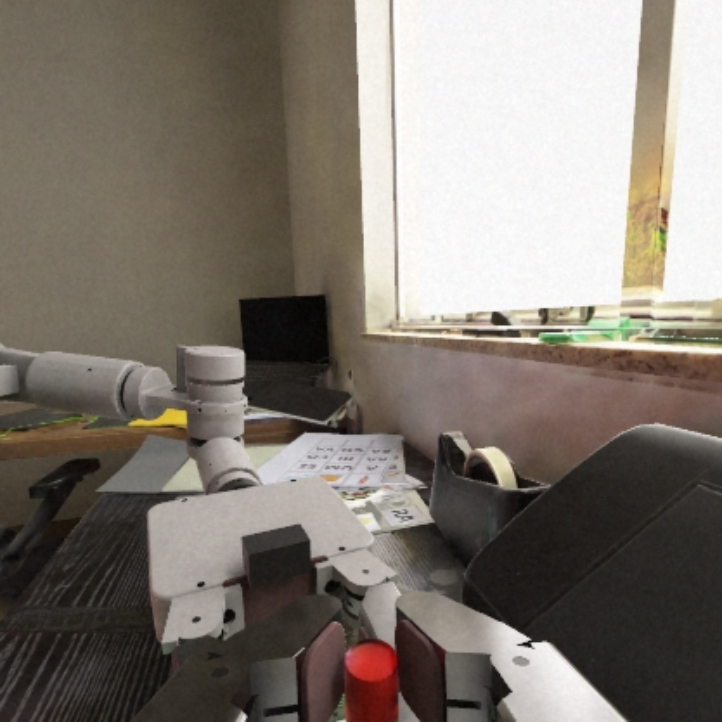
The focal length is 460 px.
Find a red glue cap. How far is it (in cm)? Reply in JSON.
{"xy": [376, 658], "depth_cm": 16.5}
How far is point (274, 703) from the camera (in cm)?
14.4
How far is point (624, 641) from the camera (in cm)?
19.8
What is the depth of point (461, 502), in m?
0.47
